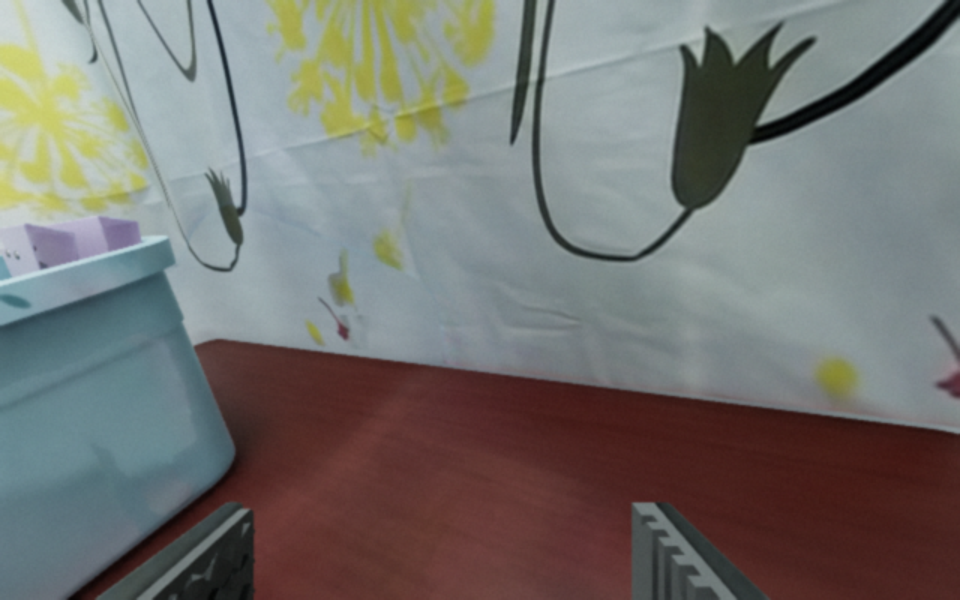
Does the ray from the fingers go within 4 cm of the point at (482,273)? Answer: No
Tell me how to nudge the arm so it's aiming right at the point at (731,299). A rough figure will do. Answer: 20 cm right, 5 cm up
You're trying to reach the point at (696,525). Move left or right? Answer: Right
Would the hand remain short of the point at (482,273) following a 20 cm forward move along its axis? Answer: Yes
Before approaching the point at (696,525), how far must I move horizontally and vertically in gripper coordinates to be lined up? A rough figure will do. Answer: 15 cm right, 10 cm down
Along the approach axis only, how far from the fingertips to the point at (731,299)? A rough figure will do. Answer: 22 cm
